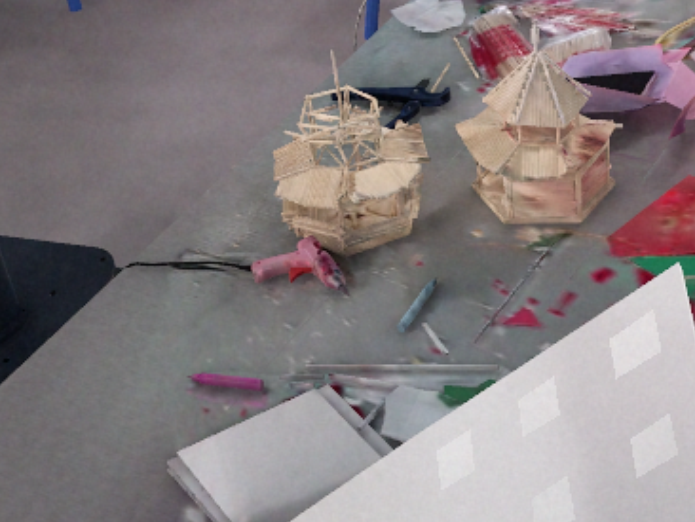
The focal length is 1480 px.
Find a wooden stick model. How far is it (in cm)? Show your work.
Pixel: (342, 205)
Edges: (296, 133), (419, 206)
Size in pixels = √((419 - 296)² + (206 - 133)²) = 143 px
Real size ≈ 21.2 cm
Depth = focal length × real size / size in pixels = 1480 × 21.2 / 143 = 219.4 cm
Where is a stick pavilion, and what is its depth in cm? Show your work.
Pixel: (542, 107)
Edges: (490, 91), (592, 208)
Size in pixels = √((592 - 490)² + (208 - 91)²) = 155 px
Real size ≈ 23.3 cm
Depth = focal length × real size / size in pixels = 1480 × 23.3 / 155 = 222.5 cm
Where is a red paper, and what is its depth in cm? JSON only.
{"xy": [673, 228], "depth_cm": 211.6}
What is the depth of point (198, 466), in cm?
181.4
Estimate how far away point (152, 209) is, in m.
3.484
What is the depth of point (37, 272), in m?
2.900
